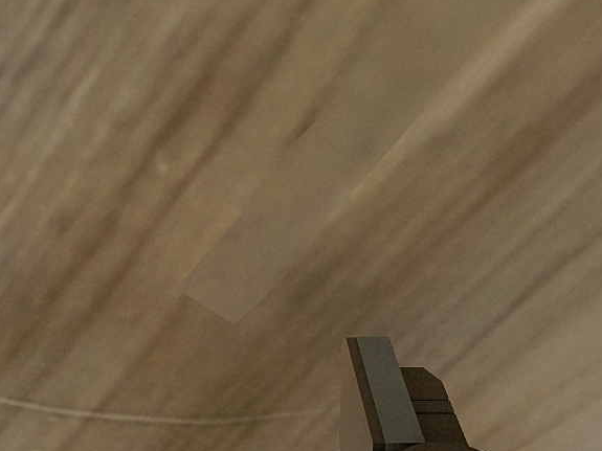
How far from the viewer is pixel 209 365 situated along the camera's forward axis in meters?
0.297

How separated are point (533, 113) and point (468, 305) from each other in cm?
5.1

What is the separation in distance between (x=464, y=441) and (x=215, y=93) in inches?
4.91

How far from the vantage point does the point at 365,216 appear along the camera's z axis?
27.6 cm

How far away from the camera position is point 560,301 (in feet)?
0.941

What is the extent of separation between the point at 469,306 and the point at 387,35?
7.2 cm

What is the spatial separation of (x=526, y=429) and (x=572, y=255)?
5.2cm

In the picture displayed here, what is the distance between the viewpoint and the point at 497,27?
253 mm

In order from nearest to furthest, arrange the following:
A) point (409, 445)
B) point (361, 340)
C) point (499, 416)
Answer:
1. point (409, 445)
2. point (361, 340)
3. point (499, 416)

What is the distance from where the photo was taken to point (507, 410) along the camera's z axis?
0.303 m

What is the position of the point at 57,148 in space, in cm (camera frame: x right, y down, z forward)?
(-5.6, -1.8, 26.8)

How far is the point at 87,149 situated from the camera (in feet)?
0.879

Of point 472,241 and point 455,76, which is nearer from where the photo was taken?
point 455,76

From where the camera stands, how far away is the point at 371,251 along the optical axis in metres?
0.280

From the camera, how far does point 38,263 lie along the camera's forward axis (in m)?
0.283

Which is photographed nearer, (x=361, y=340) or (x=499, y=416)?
(x=361, y=340)

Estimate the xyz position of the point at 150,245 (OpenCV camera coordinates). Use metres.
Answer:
(-0.036, 0.005, 0.280)

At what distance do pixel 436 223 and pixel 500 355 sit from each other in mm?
41

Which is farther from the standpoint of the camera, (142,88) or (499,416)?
(499,416)

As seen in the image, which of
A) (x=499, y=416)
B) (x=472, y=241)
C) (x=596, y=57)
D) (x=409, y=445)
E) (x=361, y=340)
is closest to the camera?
(x=409, y=445)

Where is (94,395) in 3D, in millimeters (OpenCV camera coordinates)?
(-53, 44, 302)

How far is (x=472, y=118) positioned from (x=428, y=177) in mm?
17

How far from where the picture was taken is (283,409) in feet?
0.997
